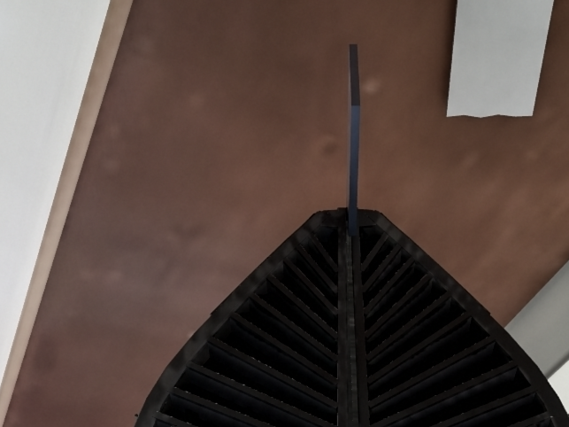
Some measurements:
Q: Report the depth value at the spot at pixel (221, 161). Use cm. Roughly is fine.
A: ~14cm
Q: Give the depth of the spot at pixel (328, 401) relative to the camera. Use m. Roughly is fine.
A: ~0.09m
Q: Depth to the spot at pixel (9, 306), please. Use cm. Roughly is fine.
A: ~10cm
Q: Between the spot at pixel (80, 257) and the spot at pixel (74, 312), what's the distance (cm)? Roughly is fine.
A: ~2cm
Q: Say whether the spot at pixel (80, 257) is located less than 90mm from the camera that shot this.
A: No
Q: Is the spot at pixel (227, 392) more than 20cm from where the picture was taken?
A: No
